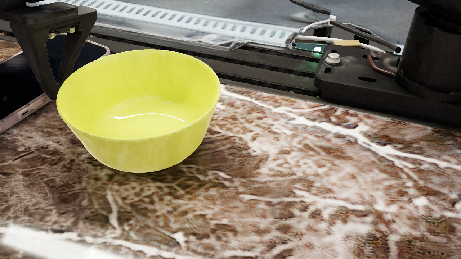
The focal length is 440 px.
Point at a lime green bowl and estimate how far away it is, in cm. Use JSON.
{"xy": [149, 91], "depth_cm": 36.5}
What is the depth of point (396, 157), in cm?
33.6
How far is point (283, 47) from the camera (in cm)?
46.5
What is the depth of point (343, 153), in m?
0.338
